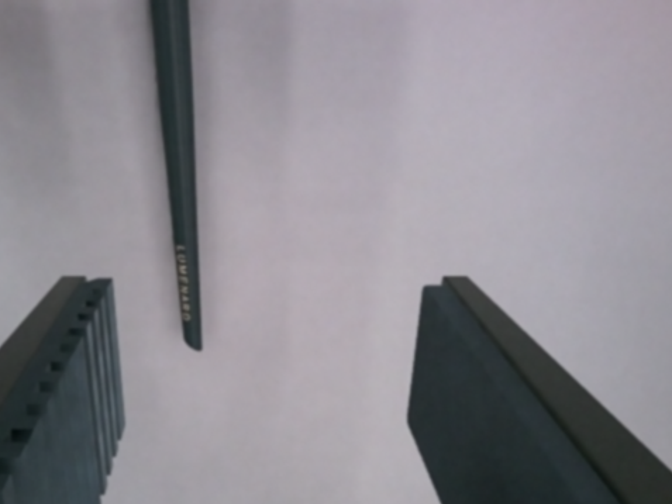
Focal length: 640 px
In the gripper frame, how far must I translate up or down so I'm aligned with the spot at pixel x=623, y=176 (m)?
0.011 up
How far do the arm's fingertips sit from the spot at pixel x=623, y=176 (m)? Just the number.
0.115
